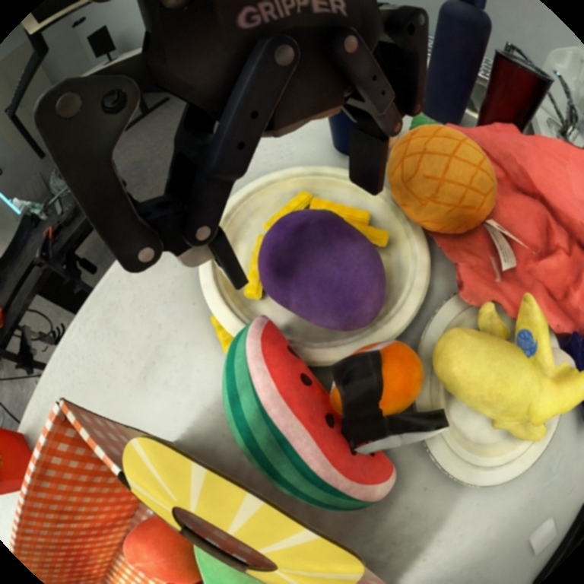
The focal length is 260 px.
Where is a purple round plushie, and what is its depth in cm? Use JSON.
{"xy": [322, 273], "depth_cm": 13.5}
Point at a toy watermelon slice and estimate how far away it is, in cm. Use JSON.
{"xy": [332, 476], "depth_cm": 9.9}
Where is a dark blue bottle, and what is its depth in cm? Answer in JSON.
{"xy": [452, 52], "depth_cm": 18.7}
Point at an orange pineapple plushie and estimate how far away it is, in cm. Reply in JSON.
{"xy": [430, 185], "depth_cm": 14.4}
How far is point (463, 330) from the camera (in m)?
0.135
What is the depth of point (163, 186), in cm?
152.4
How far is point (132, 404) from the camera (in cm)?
17.0
